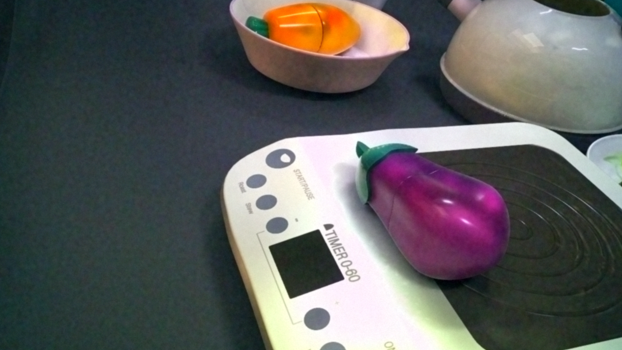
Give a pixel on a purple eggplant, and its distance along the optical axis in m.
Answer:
[458, 233], 0.199 m

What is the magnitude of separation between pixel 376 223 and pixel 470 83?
17.3 centimetres

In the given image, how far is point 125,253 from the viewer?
0.25m

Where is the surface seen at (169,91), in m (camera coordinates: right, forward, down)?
(-0.086, 0.369, -0.051)

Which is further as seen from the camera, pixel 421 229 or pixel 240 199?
pixel 240 199

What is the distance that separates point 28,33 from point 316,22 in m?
0.19

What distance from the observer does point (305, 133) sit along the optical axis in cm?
35.2

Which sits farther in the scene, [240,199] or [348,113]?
[348,113]

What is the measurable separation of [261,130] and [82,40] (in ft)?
0.50

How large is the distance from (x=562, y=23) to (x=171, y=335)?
27.6cm

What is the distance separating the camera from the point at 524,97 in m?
0.36

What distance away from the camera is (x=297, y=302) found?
8.28 inches

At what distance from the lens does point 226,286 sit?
0.811 feet

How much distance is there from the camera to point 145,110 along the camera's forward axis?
0.35 m

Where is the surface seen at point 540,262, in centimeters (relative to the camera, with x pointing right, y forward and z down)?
(8.8, 23.5, 3.4)

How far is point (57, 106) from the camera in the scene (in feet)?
1.11

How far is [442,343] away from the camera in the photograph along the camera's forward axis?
196 mm
